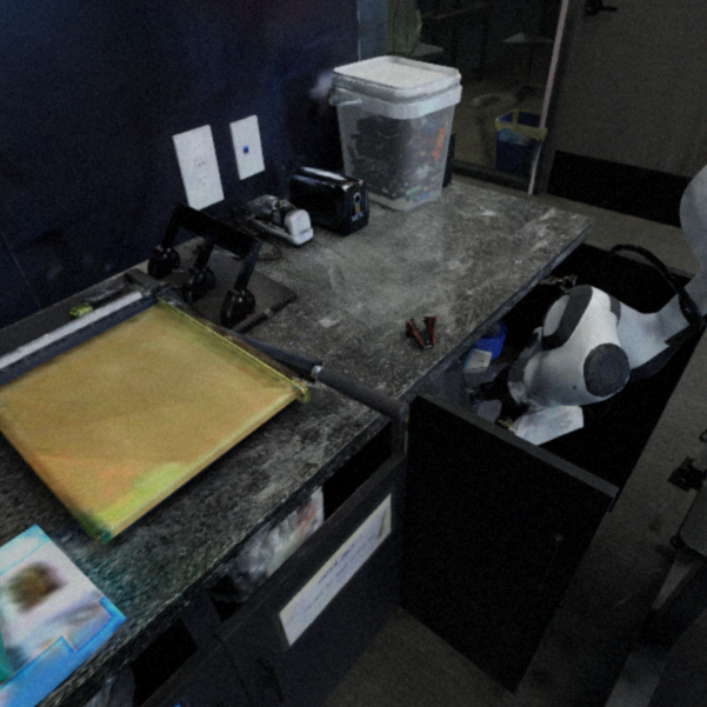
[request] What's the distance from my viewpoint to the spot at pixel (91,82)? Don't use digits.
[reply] eight hundred sixty-nine millimetres
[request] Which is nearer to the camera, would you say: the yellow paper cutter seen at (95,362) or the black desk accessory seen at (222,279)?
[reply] the yellow paper cutter
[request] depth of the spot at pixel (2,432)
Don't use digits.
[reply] six hundred forty-four millimetres
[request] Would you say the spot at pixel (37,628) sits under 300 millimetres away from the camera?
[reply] no
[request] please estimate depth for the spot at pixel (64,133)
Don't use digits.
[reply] eight hundred sixty-six millimetres
